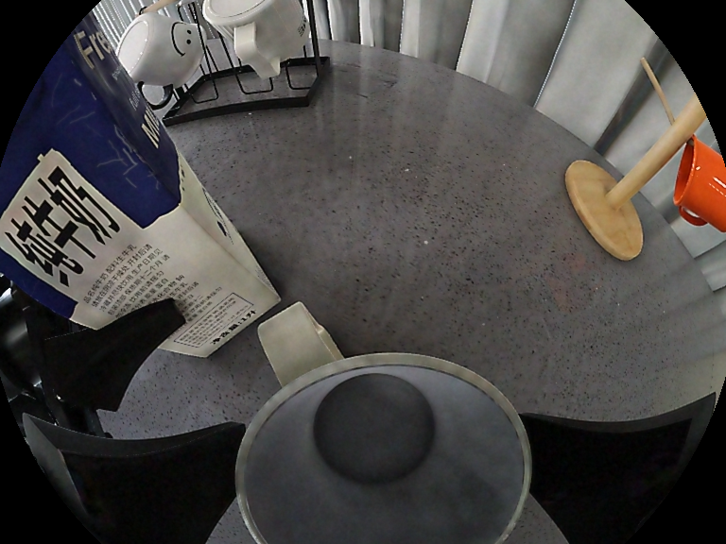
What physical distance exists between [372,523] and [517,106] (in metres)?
0.442

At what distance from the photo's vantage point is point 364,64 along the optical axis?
0.958ft

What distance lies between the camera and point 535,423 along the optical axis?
0.062 metres

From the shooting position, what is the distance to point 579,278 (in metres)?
0.171

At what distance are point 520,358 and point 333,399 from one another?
4.98 inches

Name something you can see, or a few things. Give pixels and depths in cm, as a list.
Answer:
- cream cup (433, 436): 12.7 cm
- black wire cup rack (228, 109): 24.1 cm
- wooden mug tree (606, 220): 18.0 cm

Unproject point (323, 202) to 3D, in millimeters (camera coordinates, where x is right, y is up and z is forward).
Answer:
(-30, 53, 194)

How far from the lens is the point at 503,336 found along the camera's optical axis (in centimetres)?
15.5

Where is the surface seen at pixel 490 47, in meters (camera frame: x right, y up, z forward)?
(0.170, 0.301, 0.226)

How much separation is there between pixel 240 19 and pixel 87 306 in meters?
0.215

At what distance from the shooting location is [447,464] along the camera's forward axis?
96mm

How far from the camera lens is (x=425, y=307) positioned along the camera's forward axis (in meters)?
0.164

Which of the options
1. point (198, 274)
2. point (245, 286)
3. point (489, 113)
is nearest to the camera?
point (198, 274)

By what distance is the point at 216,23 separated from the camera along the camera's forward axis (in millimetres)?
114

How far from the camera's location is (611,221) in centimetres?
18.0

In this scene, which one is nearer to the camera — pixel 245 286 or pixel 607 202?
pixel 245 286

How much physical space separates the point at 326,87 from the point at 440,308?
28.8 centimetres

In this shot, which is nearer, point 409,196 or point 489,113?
point 409,196
